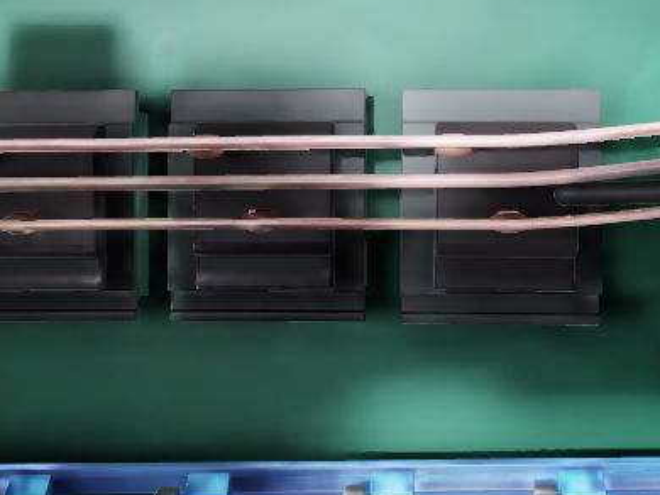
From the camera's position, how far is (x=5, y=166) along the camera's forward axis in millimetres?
235

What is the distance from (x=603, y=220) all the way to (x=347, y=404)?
0.262ft

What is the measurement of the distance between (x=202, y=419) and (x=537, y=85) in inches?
4.58

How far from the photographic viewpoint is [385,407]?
0.26 meters

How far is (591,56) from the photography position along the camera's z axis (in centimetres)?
24.8

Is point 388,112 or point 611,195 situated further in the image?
point 388,112

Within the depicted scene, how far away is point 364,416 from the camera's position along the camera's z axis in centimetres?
25.9

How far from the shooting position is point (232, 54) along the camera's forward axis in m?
0.26

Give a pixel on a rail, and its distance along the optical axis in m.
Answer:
(36,228), 0.225 m

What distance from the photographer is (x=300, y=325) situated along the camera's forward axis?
25.9 centimetres

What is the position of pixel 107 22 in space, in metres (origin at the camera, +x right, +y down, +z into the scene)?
(-0.055, -0.056, 0.257)

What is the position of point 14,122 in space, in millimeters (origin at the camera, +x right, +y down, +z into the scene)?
(-75, -30, 247)

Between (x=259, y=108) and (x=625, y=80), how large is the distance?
8.7 cm

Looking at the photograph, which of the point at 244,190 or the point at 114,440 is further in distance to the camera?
the point at 114,440

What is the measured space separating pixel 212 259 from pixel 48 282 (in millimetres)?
38

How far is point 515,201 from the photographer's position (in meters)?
0.23

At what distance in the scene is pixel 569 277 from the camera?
23.4 centimetres

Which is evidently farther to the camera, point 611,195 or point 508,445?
point 508,445
